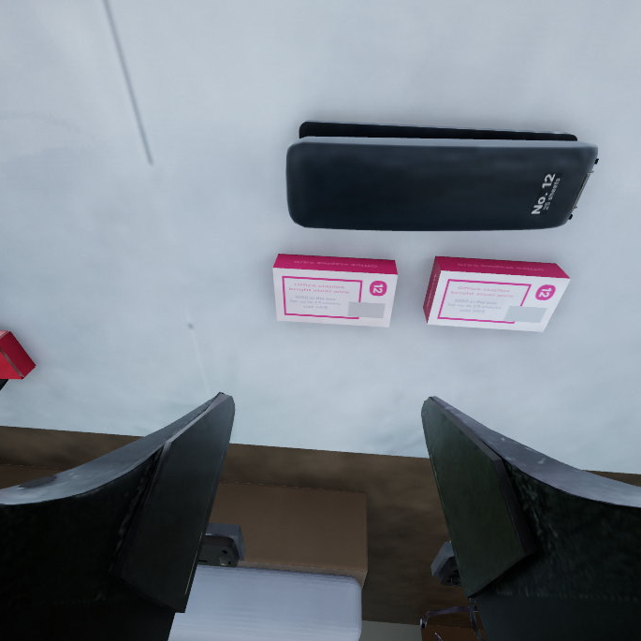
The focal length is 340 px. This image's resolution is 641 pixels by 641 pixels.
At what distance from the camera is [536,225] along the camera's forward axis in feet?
0.449

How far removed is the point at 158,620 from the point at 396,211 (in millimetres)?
143

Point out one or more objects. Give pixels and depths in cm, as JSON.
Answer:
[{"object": "black stapler", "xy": [317, 179], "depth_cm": 12.2}, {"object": "staple box", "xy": [527, 287], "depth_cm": 17.7}]

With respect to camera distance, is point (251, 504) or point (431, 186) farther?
point (251, 504)

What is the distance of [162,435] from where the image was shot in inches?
3.87

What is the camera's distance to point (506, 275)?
0.173 metres

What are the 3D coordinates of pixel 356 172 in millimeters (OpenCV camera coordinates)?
(13, -52, 119)

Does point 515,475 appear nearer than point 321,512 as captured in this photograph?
Yes

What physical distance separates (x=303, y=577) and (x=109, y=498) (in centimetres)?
156.8

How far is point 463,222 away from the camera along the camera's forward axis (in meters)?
0.132

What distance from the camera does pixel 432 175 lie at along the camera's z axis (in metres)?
0.120

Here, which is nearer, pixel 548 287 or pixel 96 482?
pixel 96 482

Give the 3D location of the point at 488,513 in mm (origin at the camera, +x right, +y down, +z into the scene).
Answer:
(43, 49, 87)

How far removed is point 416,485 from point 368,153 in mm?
1627

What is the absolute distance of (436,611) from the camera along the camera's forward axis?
476 mm

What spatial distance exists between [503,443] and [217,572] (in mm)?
1610

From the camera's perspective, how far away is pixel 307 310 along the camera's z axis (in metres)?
0.198

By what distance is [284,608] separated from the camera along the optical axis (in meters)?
1.254
